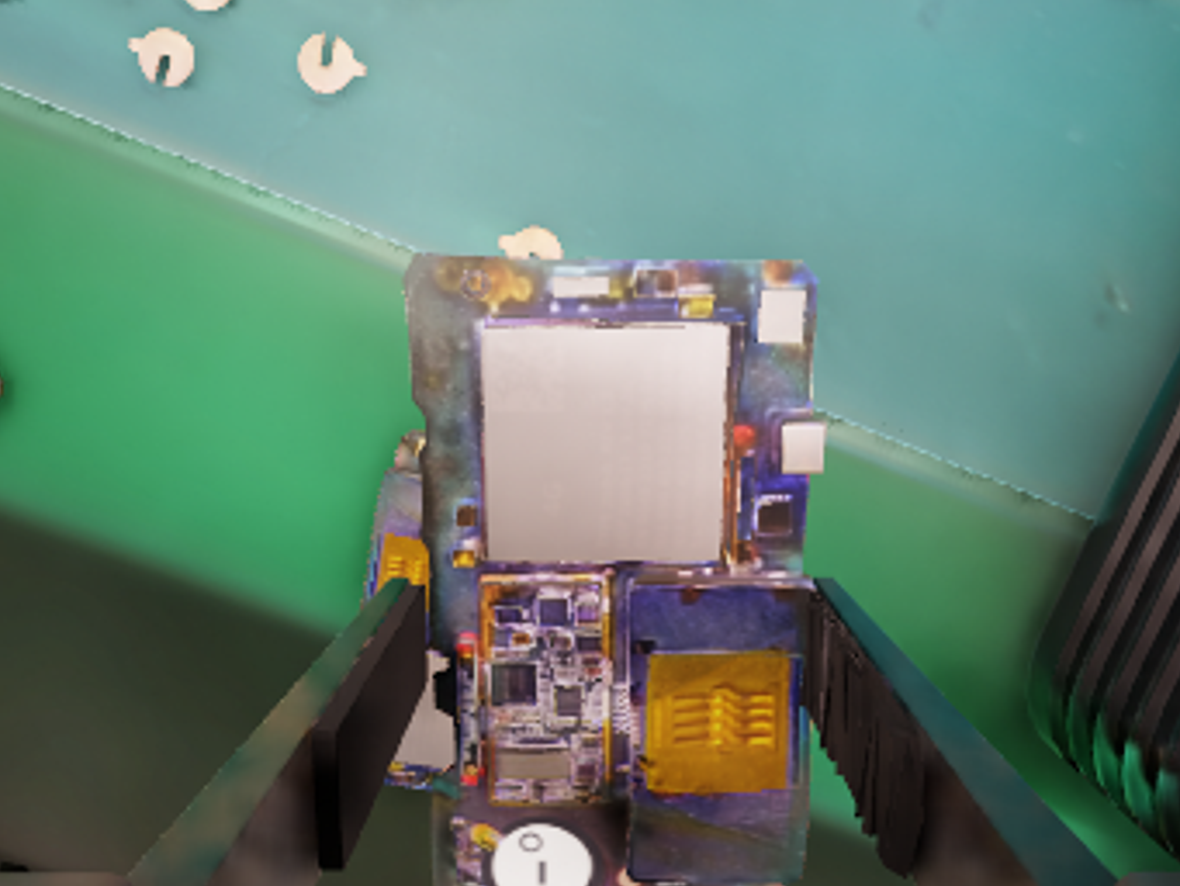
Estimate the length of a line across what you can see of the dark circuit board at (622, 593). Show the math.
Physical size ~ 6.8 cm
Endpoints: (429, 600), (815, 587)
Apparent size = sqrt((815 - 429)**2 + (600 - 587)**2) = 386 px
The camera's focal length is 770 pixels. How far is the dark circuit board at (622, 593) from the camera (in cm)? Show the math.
Depth = focal length * physical size / apparent size = 770 * 6.8 / 386 = 13.6 cm
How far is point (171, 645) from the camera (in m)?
0.275
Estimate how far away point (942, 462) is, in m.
0.271
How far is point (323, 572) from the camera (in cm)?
27.2
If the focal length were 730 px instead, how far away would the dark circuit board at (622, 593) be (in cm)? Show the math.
Depth = focal length * physical size / apparent size = 730 * 6.8 / 386 = 12.9 cm
